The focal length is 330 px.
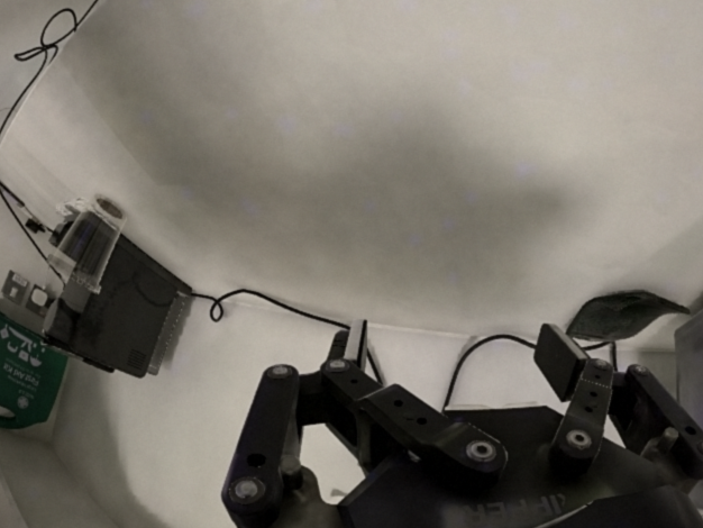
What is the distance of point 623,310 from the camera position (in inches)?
11.61

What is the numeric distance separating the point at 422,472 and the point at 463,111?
0.607ft

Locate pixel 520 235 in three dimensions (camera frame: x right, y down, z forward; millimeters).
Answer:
(146, -25, 259)

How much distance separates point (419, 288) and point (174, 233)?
0.37 m

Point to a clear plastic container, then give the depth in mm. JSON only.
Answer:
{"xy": [102, 214], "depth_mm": 397}

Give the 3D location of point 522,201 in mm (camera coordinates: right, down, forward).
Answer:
(129, -48, 224)

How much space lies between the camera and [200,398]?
608 mm

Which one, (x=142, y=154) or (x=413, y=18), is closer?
(x=413, y=18)

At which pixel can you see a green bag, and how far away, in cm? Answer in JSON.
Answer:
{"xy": [26, 389], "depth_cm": 57.8}

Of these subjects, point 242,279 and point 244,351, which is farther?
point 244,351

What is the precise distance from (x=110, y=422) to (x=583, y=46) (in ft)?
3.51

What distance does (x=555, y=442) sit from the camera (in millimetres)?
58

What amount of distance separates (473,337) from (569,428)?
48.2cm

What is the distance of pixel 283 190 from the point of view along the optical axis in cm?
29.6

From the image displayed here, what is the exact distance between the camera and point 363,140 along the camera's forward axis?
219mm

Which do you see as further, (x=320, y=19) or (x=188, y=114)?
(x=188, y=114)

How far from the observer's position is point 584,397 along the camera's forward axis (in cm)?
7.4

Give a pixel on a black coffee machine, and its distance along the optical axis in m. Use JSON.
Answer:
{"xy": [115, 312], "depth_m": 0.520}

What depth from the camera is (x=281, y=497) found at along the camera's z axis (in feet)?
0.20

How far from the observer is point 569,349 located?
0.11 metres
